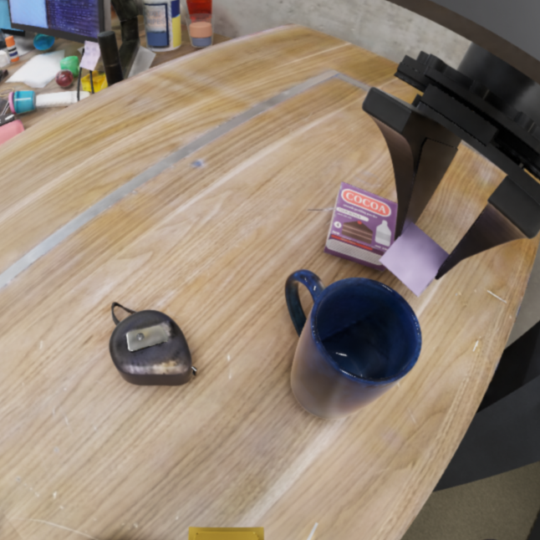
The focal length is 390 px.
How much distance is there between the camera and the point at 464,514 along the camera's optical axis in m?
1.050

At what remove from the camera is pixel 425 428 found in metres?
0.328

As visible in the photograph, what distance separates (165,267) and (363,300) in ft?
0.679

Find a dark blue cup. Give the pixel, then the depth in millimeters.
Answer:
(364, 321), 318 millimeters

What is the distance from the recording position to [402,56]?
82.9 cm

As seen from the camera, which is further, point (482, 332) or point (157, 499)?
point (482, 332)

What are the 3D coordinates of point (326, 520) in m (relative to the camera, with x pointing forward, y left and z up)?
(0.270, -0.052, -0.198)

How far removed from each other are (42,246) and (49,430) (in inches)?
8.51

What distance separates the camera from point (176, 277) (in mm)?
391

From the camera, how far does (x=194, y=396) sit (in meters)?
0.319

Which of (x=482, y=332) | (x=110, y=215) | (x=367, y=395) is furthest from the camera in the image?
(x=110, y=215)

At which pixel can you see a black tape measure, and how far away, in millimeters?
[162,348], 303 millimeters

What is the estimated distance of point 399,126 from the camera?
0.136m

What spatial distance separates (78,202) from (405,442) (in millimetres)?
449

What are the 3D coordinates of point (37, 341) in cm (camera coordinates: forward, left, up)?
(32.7, 22.3, -6.5)

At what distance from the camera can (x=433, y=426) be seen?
1.082 feet

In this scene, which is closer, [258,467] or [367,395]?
[367,395]

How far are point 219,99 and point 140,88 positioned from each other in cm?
14.8

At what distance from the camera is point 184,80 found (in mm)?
652
